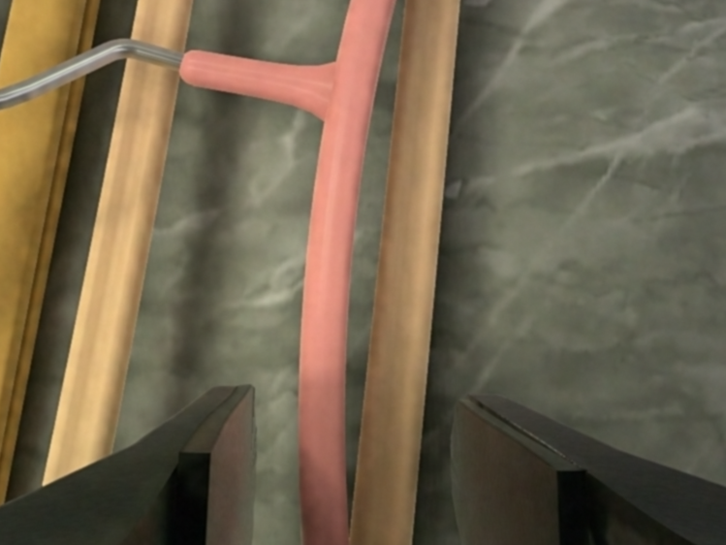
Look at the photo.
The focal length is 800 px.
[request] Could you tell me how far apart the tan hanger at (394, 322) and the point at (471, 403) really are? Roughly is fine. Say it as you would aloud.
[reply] Two centimetres
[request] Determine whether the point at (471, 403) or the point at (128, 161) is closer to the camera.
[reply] The point at (471, 403)
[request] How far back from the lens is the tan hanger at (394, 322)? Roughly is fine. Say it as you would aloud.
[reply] Twelve centimetres
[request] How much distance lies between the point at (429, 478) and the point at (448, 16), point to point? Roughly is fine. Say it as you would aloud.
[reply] Seven centimetres
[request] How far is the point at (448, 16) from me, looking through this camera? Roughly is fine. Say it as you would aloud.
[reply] Thirteen centimetres
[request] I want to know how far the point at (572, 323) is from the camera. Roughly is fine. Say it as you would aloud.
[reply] Thirteen centimetres
